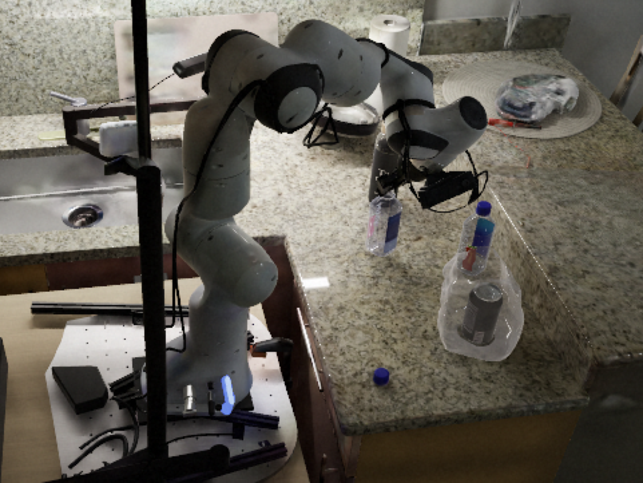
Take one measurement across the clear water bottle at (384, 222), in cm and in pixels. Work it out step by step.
Physical span ≈ 7.1 cm
Edges: (367, 220), (399, 224)
Span in pixels = √((399 - 367)² + (224 - 220)²) = 32 px
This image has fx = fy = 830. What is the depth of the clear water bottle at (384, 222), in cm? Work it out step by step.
Depth = focal length × physical span / span in pixels = 830 × 7.1 / 32 = 184.2 cm
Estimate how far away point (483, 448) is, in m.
1.679
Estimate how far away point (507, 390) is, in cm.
160.8
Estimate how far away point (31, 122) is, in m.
2.396
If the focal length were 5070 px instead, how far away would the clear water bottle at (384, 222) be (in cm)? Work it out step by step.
Depth = focal length × physical span / span in pixels = 5070 × 7.1 / 32 = 1124.9 cm
